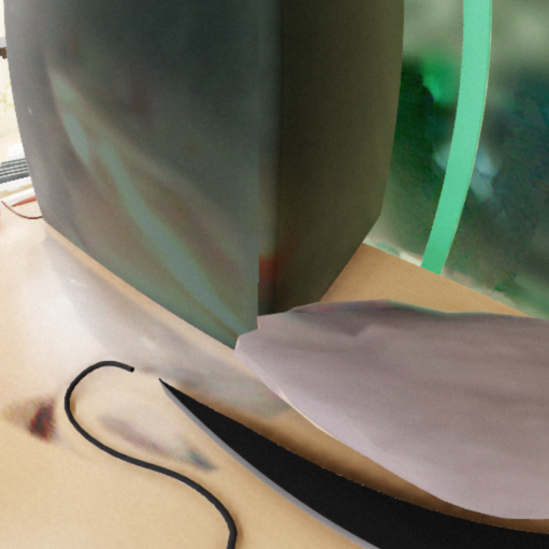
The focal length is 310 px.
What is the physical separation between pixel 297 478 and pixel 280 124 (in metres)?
0.140

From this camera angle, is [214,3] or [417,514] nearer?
[214,3]

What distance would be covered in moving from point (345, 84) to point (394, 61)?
0.123m

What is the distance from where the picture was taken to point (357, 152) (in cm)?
18.1

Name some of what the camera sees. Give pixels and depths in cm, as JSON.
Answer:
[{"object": "green metal grille", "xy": [482, 16], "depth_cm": 15.8}, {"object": "pale greyish-mauve sheet", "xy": [374, 392], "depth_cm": 9.0}, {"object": "black curved strip", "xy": [369, 517], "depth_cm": 10.0}]

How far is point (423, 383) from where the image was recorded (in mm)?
89

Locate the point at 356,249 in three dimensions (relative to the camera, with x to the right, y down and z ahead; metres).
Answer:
(0.072, -0.021, 0.271)

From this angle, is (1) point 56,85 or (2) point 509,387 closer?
(2) point 509,387

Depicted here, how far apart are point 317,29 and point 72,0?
0.148 m

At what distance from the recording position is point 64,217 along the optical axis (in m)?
0.251

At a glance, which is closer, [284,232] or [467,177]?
[284,232]

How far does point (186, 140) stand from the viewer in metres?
0.118

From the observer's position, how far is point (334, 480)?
11.5 centimetres

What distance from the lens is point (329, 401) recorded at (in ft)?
0.294

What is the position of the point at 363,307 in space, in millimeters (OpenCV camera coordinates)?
(35, 14, 121)

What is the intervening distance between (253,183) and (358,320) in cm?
6.5

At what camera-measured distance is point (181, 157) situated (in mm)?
125

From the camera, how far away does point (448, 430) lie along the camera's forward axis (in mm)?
75
